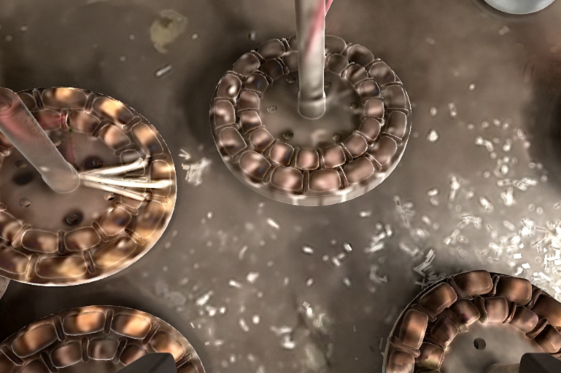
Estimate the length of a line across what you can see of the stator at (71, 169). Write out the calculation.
Actual size ~ 13.5 cm
Edge pixels: (71, 87), (71, 285)
Size in pixels = 285 - 87 = 198 px
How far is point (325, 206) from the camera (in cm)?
30.8
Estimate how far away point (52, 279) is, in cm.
25.3
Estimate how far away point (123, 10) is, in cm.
33.4
